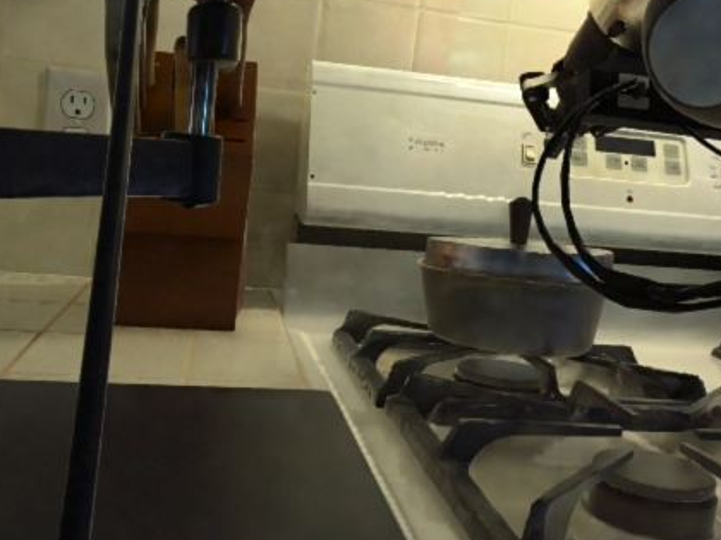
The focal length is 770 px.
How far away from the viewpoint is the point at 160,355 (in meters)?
0.56

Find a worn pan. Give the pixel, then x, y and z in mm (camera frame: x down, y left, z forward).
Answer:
(507, 324), at (41, -110, 576)

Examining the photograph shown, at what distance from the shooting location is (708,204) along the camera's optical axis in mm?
817

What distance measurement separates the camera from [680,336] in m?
0.85

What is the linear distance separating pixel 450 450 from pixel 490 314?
7.51 inches

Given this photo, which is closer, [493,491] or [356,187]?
[493,491]

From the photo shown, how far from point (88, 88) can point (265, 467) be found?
578 mm

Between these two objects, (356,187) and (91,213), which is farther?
(91,213)

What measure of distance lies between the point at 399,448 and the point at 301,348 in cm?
22.3

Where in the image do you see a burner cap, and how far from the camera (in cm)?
[498,371], 64.4 cm

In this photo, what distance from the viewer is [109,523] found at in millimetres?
294

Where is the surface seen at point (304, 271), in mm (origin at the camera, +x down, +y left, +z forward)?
(1, 56, 774)

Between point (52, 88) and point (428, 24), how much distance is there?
1.364 ft

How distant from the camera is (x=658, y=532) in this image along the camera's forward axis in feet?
1.31

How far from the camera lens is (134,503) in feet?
1.02

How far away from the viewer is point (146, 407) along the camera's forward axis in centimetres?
42.3

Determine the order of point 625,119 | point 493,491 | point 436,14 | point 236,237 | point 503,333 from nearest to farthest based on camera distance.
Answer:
point 493,491, point 625,119, point 503,333, point 236,237, point 436,14

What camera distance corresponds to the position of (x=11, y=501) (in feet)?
1.00

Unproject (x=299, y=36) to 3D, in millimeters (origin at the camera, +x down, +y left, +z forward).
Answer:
(-260, 68, 838)
